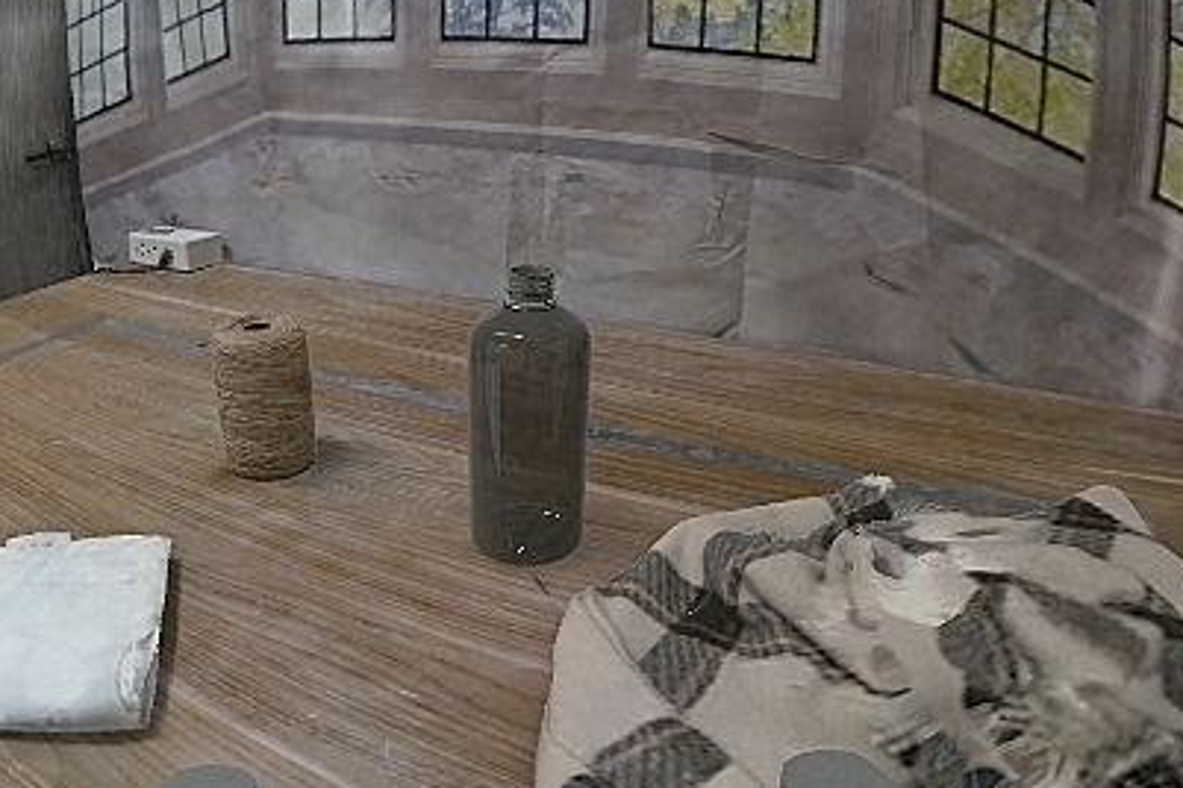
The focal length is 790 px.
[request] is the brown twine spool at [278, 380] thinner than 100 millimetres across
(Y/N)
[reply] Y
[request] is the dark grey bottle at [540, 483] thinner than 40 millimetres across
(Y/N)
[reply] N
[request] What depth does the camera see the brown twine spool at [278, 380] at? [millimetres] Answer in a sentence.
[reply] From the viewpoint of this photo, the brown twine spool at [278, 380] is 506 millimetres away.
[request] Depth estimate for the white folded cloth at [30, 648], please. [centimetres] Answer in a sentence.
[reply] Looking through the camera, the white folded cloth at [30, 648] is about 32.1 centimetres away.
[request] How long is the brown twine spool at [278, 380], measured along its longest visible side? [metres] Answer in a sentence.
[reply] In the real world, the longest dimension of the brown twine spool at [278, 380] is about 0.117 metres.
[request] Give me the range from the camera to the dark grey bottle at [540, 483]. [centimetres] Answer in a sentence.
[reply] From where the picture was taken, the dark grey bottle at [540, 483] is about 41.7 centimetres away.
